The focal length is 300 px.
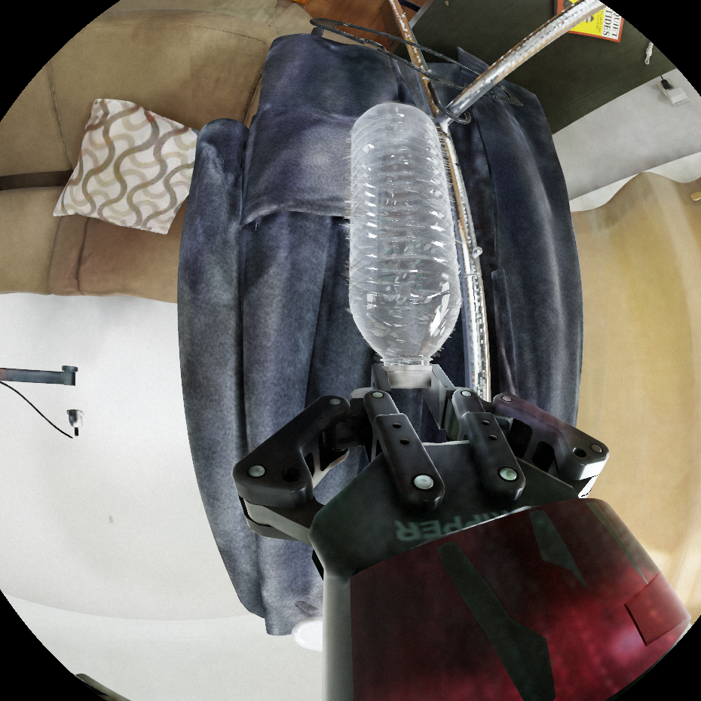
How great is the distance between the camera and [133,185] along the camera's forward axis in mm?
566

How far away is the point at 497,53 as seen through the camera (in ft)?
1.24

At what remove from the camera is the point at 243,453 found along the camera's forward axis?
0.798ft

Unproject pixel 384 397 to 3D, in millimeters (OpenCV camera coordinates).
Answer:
(14, 20, 121)

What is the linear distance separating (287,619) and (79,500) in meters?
1.49

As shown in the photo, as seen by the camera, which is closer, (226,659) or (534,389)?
(534,389)

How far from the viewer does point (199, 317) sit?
233 millimetres

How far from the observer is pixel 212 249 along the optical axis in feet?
0.78

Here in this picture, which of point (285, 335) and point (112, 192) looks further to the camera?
point (112, 192)

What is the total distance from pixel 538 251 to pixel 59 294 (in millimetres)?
1460

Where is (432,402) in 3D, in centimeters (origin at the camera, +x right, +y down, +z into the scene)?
(4.4, 2.8, 15.4)

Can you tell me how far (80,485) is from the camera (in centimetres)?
89.3

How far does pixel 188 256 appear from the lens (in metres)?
0.24

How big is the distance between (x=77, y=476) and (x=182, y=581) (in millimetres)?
757

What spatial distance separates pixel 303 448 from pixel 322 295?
209 mm

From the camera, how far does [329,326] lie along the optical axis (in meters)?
0.27

